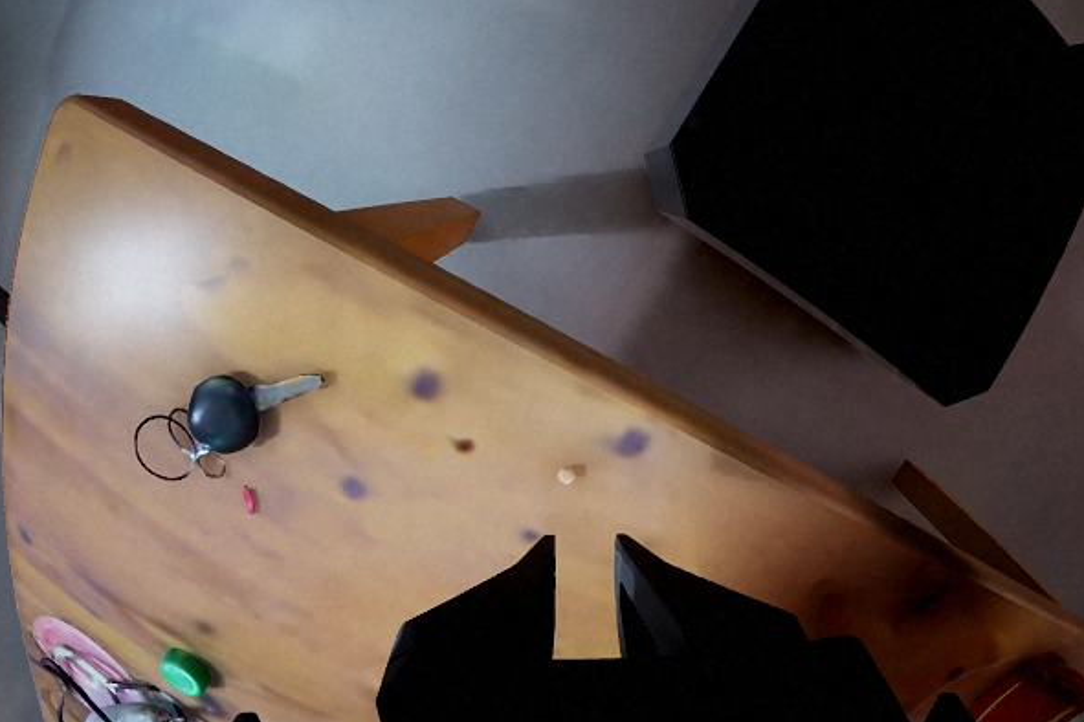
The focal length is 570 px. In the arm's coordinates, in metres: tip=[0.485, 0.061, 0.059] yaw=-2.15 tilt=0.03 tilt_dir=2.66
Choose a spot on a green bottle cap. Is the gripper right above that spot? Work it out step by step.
Green bottle cap: at (173, 669)
Going straight down, the gripper lands at: (579, 464)
Error right in the image ≈ -0.218 m
Error up in the image ≈ -0.138 m
Image right, in the arm's axes = (cos(yaw), sin(yaw)) = (cos(-2.15), sin(-2.15)) = (-0.547, -0.837)
Image up, in the arm's axes = (-sin(yaw), cos(yaw)) = (0.837, -0.547)
Move = error right · image right + error up · image up = -0.218 · (-0.547, -0.837) + (-0.138) · (0.837, -0.547) = (0.004, 0.258) m
Goal = tip + move = (0.485, 0.061) + (0.004, 0.258) = (0.489, 0.319) m
Distance to move = √(0.004² + 0.258²) = 0.258 m
Lined up (within 0.02 m)? 0.258 ≥ 0.02, so no
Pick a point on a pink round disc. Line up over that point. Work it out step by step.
Pink round disc: at (44, 636)
Going straight down, the gripper lands at: (579, 464)
Error right in the image ≈ -0.366 m
Error up in the image ≈ -0.168 m
Image right, in the arm's axes = (cos(yaw), sin(yaw)) = (cos(-2.15), sin(-2.15)) = (-0.547, -0.837)
Image up, in the arm's axes = (-sin(yaw), cos(yaw)) = (0.837, -0.547)
Move = error right · image right + error up · image up = -0.366 · (-0.547, -0.837) + (-0.168) · (0.837, -0.547) = (0.060, 0.398) m
Goal = tip + move = (0.485, 0.061) + (0.060, 0.398) = (0.545, 0.459) m
Distance to move = √(0.060² + 0.398²) = 0.402 m
Already lined up (within 0.02 m)? 0.402 ≥ 0.02, so no
